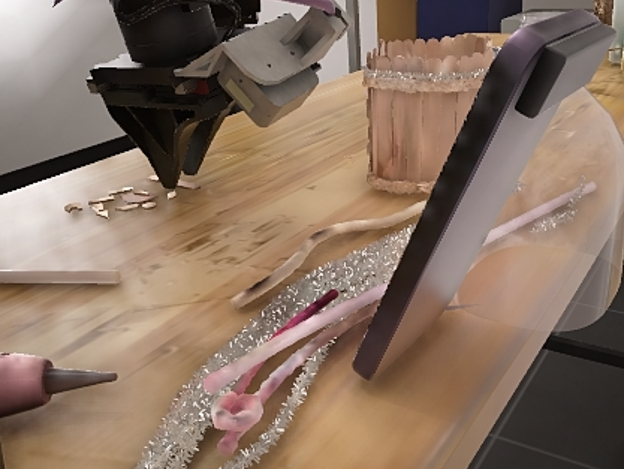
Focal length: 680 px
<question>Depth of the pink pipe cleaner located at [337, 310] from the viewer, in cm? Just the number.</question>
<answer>29.9</answer>
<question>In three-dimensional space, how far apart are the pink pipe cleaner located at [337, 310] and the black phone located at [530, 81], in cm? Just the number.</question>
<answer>14.2</answer>
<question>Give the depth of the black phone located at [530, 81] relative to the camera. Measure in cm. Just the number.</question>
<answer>19.2</answer>
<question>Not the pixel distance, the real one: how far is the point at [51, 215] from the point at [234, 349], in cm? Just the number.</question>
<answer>25.4</answer>
